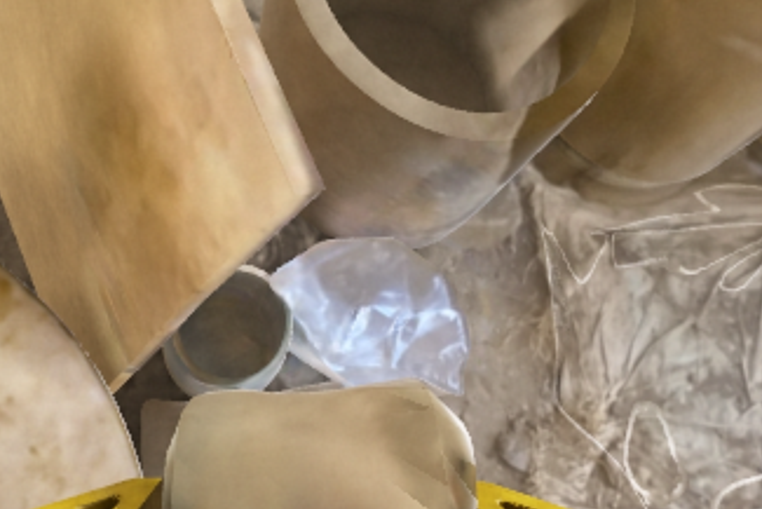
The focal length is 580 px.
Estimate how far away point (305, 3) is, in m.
0.375
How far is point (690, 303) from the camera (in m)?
0.643
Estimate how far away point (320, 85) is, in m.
0.396
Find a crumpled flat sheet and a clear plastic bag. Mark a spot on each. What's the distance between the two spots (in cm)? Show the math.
Crumpled flat sheet: pixel (662, 324), depth ≈ 62.6 cm
Clear plastic bag: pixel (369, 284), depth ≈ 45.4 cm
Offset across the image ≈ 33.5 cm
Depth offset = 62.6 − 45.4 = 17.2 cm
Total distance = √(offset across the image² + depth offset²) = √(33.5² + 17.2²) = 37.7 cm
